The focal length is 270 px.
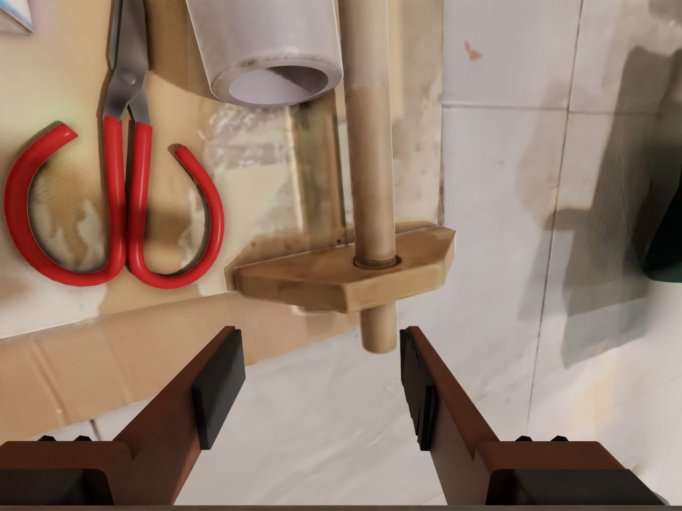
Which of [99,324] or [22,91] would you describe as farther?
[99,324]

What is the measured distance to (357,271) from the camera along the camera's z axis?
0.188 m

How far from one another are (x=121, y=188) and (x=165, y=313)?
0.328 feet

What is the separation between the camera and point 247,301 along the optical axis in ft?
0.782

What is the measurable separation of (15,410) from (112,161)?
0.198 metres

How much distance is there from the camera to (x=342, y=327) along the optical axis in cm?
27.7

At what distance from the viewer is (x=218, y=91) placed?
0.496 feet

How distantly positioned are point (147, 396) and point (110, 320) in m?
0.073

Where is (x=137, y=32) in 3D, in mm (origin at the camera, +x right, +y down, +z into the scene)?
(-118, -130, 159)

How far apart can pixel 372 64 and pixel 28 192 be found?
0.717 ft

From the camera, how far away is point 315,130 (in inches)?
8.27

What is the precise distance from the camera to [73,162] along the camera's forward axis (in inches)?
6.57

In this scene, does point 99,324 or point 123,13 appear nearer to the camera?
point 123,13

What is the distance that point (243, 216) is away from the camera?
206 millimetres

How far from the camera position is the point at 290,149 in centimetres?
20.7

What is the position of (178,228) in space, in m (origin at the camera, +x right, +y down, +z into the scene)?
(-0.115, -0.019, 0.193)
